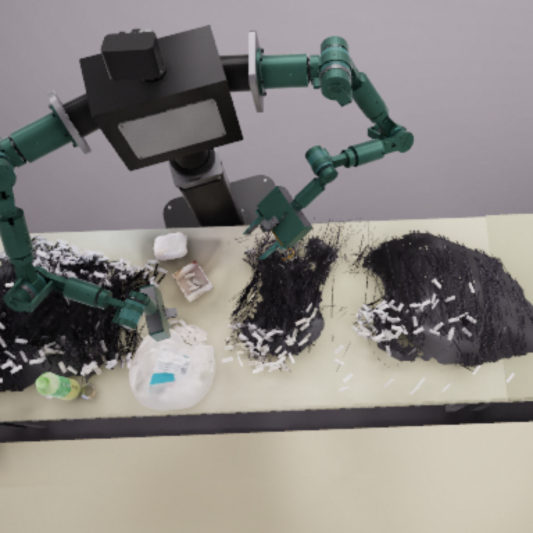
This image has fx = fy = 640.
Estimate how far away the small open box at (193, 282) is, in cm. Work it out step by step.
True size ≈ 10.8 cm
Opposite edges: (184, 267), (201, 295)
Apparent size = √((201 − 184)² + (295 − 267)²) = 33 px
Depth = focal length × true size ÷ apparent size = 640 × 10.8 ÷ 33 = 209.5 cm
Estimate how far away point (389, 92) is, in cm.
316.2
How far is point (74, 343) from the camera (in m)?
1.990
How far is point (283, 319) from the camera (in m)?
2.022
